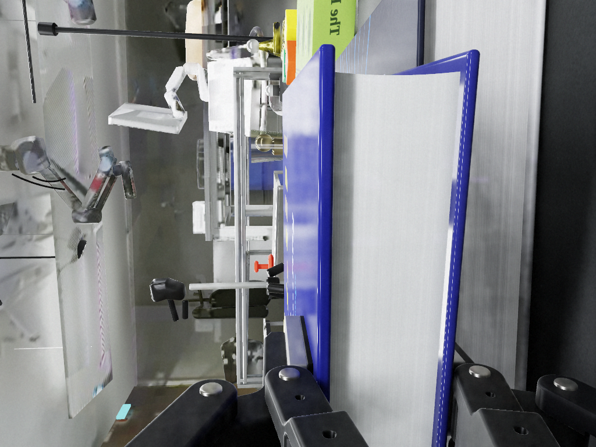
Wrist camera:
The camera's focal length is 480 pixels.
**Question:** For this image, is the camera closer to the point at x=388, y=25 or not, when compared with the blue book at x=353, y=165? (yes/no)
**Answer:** no

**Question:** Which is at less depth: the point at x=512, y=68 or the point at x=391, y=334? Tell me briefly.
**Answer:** the point at x=391, y=334

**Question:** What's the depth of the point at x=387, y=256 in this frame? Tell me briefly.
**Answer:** About 11.4 centimetres.

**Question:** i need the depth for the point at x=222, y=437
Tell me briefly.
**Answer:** Maybe 10.6 centimetres.

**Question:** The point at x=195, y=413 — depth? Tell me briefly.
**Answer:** Its depth is about 10.0 centimetres.

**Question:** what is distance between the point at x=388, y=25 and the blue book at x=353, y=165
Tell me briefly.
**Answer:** The distance is about 11.5 centimetres.

